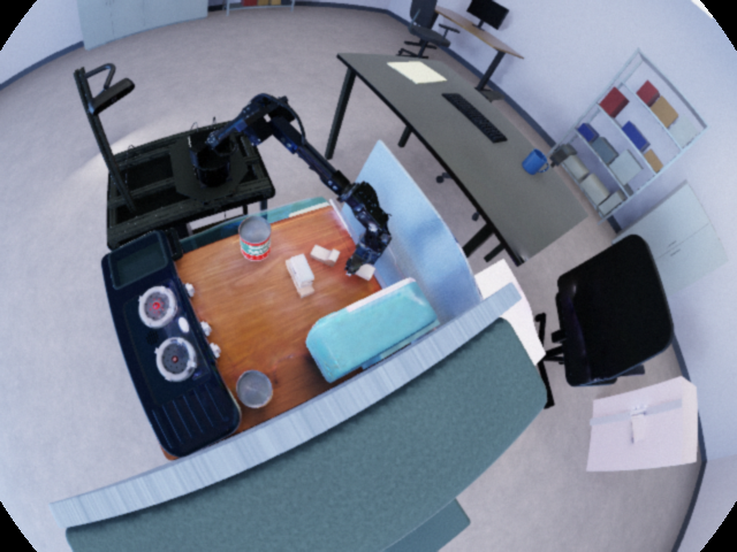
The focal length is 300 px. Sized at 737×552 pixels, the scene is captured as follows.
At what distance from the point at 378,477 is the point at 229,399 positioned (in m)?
0.33

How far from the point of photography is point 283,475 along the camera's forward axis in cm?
22.8

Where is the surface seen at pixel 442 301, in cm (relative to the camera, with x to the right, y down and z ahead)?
(18.8, 6.5, 73.4)

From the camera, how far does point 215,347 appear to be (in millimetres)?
499

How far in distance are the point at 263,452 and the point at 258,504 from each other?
0.06 meters

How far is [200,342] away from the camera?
0.48 metres

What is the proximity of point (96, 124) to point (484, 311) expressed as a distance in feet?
2.57

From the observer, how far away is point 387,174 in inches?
31.15

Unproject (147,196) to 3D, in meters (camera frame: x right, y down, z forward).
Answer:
(-0.616, -0.224, 0.651)

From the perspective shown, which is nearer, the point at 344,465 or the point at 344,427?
the point at 344,465

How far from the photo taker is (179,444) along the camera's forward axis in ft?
1.28

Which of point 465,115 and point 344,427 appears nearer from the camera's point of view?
point 344,427

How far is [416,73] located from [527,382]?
1.49 meters

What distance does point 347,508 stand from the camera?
0.23 m

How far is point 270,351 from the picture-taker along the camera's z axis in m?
0.56

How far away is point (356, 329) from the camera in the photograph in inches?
18.54

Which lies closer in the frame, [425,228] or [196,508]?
[196,508]
